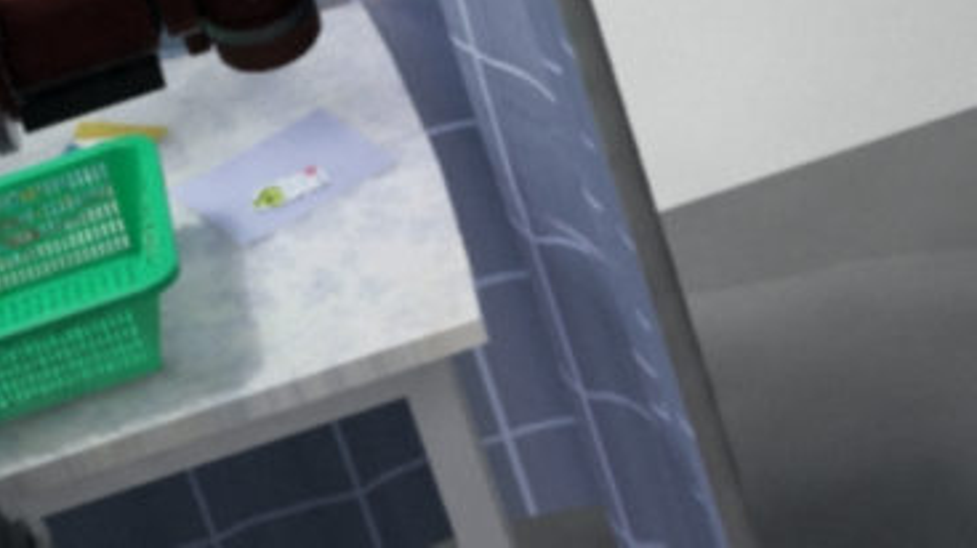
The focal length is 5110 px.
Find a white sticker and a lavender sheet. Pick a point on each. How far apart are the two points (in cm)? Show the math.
White sticker: at (296, 184), depth ≈ 439.0 cm
Lavender sheet: at (203, 192), depth ≈ 442.6 cm
Offset across the image ≈ 8.1 cm
Depth offset = 442.6 − 439.0 = 3.6 cm
Straight-line distance = √(offset across the image² + depth offset²) = √(8.1² + 3.6²) = 8.9 cm
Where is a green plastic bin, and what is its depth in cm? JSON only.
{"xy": [57, 352], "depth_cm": 426.9}
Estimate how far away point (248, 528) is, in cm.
492.6
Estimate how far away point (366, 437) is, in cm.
488.1
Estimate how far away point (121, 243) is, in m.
4.360
